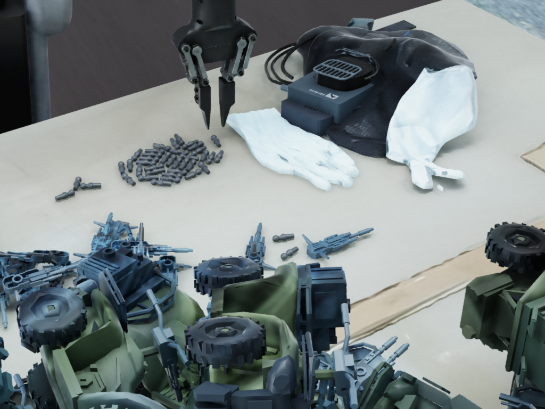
the toy gun at pixel <101, 241> z distance from camera: 115.5 cm
estimated depth of the green toy vehicle at pixel <273, 333>: 67.0 cm
closest to lens, the surface at <112, 270> or the white glove at pixel <416, 132>: the surface at <112, 270>
larger camera distance the surface at <534, 287> or the surface at <208, 90>: the surface at <208, 90>
the surface at <29, 325> depth (from camera): 73.5 cm
extra depth of the surface at <196, 100> over the surface at <120, 406>: 63.1 cm
